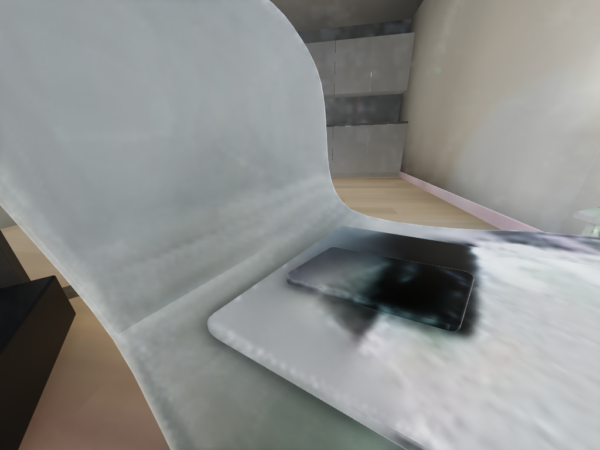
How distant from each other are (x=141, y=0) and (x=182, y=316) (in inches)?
10.13

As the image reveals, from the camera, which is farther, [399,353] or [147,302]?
[147,302]

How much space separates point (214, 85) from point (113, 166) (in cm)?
14.1

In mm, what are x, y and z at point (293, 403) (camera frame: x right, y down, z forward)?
(-4, 110, 127)

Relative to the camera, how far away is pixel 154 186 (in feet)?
0.59

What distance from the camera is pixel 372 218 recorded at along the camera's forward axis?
40.3 cm

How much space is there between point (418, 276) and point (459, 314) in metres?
0.05

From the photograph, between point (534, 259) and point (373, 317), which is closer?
point (373, 317)

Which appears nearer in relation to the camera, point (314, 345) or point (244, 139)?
point (314, 345)

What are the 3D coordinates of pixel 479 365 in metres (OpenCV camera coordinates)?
(0.107, 0.084, 0.124)

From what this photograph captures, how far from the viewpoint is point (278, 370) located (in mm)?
131

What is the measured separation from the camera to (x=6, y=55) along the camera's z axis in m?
0.11

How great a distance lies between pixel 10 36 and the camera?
0.377 feet

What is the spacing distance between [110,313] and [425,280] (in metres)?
0.24

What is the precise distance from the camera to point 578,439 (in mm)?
93

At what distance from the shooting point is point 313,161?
39.0 centimetres

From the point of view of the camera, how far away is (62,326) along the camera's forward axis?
60.8 centimetres
